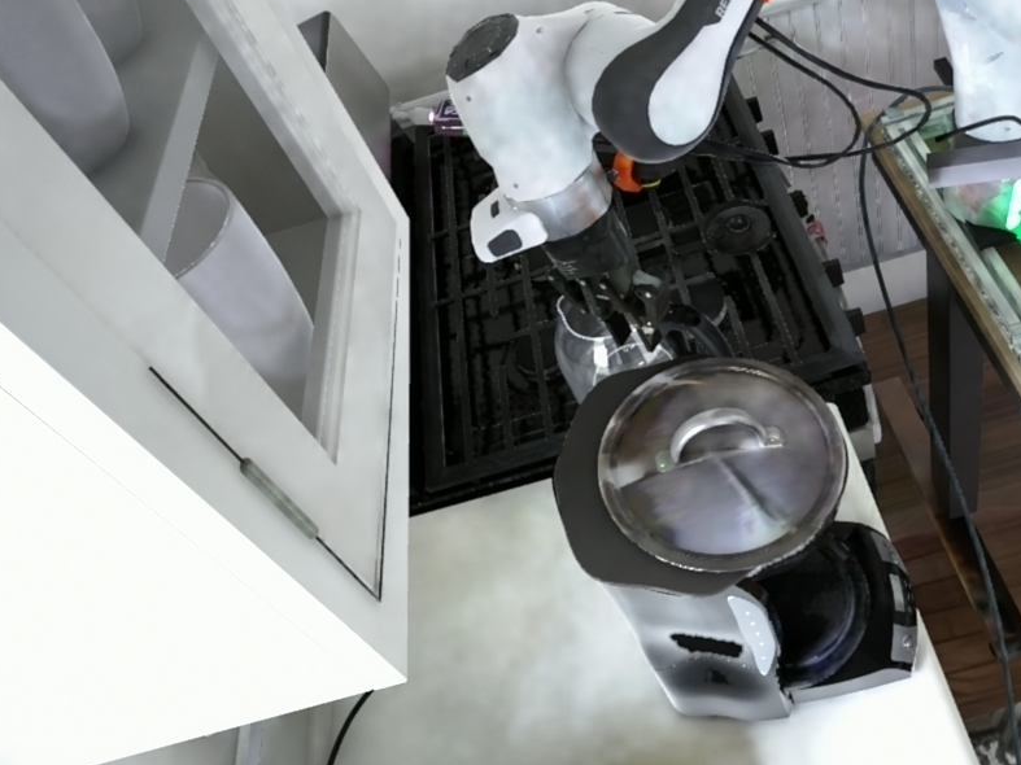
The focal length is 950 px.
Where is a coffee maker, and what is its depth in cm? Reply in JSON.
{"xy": [738, 661], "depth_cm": 83.3}
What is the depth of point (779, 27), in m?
1.754
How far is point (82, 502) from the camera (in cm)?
35.5
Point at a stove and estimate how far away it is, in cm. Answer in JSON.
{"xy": [445, 475], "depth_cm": 113.6}
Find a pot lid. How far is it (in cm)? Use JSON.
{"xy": [688, 495], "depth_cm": 71.0}
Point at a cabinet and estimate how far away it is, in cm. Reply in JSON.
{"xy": [118, 31], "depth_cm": 41.5}
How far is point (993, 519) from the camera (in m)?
1.917
